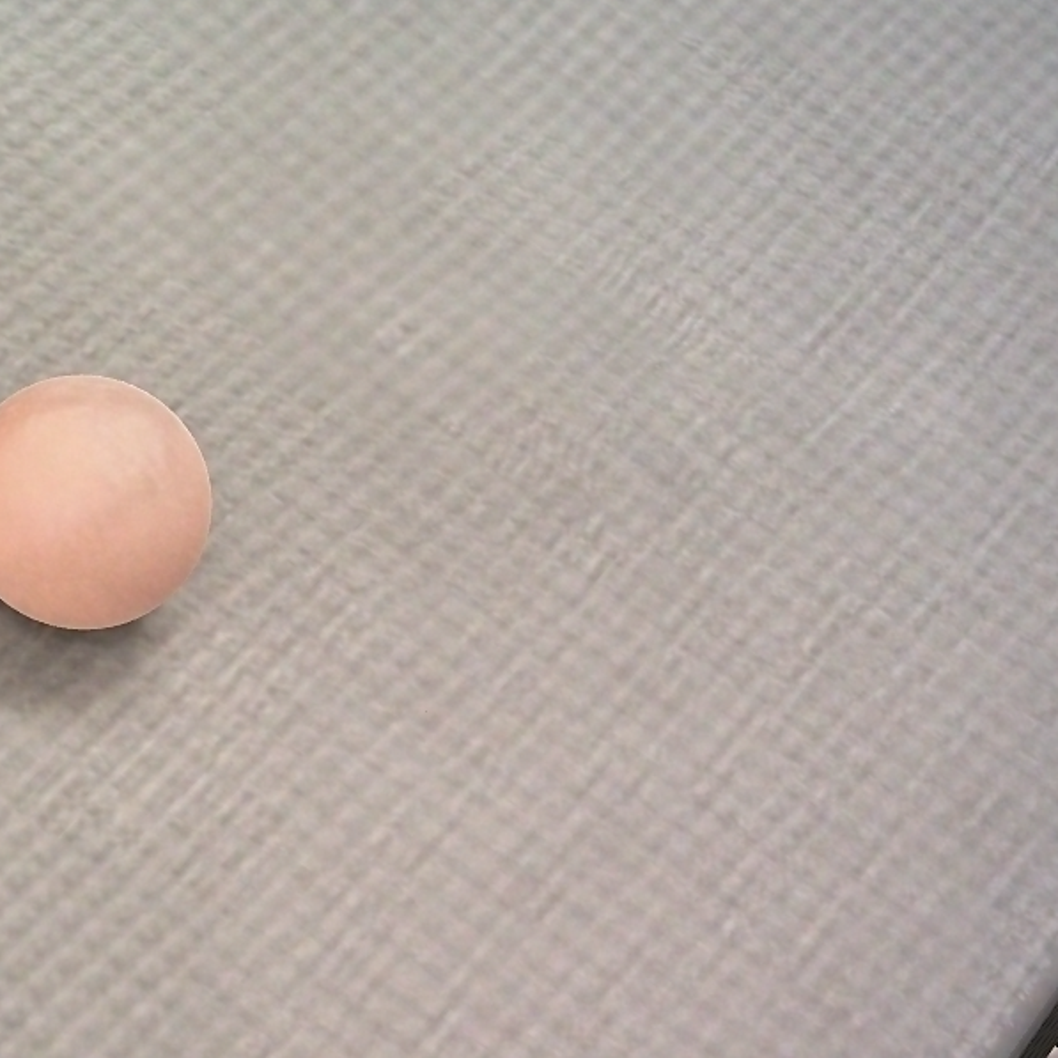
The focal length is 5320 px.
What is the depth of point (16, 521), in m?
1.26
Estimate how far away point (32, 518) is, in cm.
125.7
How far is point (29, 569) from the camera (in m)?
1.26
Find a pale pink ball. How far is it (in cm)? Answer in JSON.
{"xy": [89, 493], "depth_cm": 125.5}
